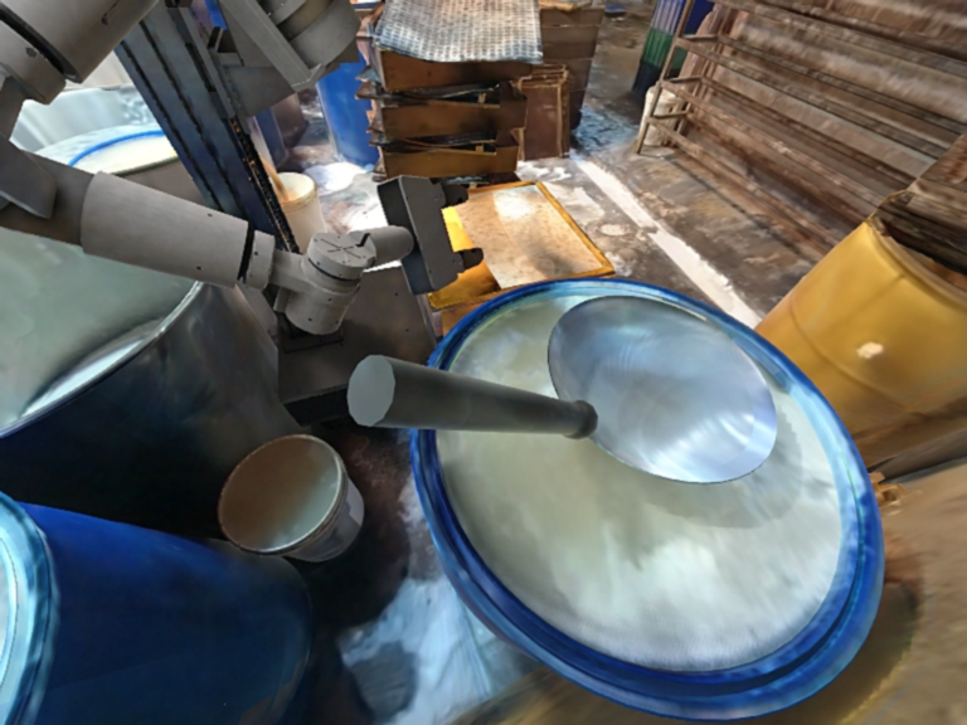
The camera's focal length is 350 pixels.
Estimate the beige bucket seen at [260, 505]'s real width, not how big it looks in the image.
I'd put it at 41 cm.
From where the camera stands, is the beige bucket seen at [260, 505] or the metal scoop seen at [602, 378] closer?
Going with the metal scoop.
